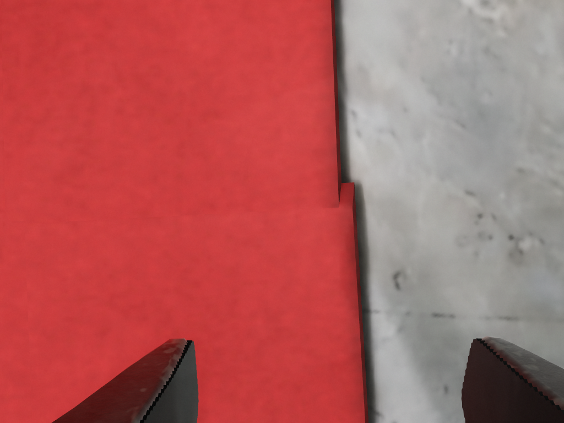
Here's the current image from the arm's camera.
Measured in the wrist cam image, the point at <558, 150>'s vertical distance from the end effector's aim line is 0.9 centimeters up.
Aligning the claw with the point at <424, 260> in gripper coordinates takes 2.8 centimeters right and 1.5 centimeters down.
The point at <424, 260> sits 6.8 centimeters from the gripper's fingertips.
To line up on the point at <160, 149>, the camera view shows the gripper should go up.
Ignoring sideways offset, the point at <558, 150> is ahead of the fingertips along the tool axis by 7.5 centimeters.
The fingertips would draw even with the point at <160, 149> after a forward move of 6.3 centimeters.
